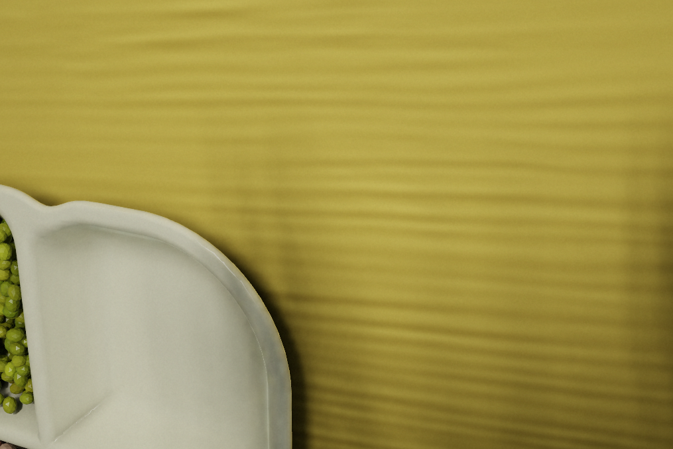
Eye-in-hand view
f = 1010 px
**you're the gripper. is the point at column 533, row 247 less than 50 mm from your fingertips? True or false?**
false

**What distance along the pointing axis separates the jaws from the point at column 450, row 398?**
around 85 mm

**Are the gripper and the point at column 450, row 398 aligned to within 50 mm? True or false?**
false

